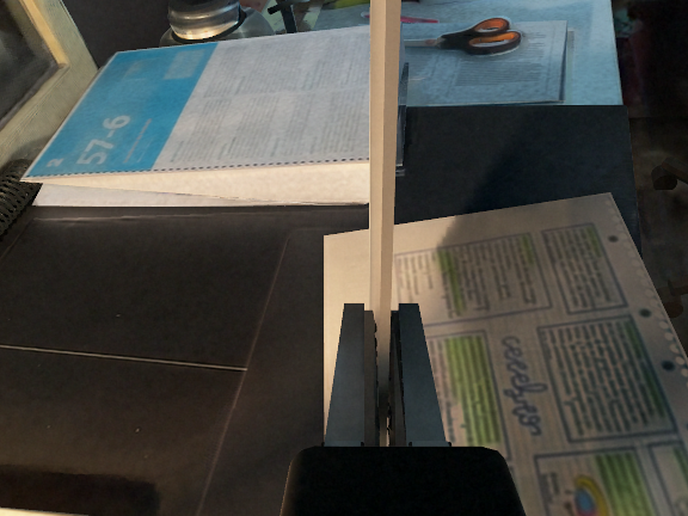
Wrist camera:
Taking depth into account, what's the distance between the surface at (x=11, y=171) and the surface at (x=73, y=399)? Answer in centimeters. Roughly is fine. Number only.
28

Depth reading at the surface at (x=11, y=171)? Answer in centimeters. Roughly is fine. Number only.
62

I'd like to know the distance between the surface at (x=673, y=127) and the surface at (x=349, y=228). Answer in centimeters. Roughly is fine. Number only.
149

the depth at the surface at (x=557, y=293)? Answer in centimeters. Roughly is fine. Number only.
42

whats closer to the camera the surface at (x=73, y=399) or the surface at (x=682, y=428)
surface at (x=682, y=428)

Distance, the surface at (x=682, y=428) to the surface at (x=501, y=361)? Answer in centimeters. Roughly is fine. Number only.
10

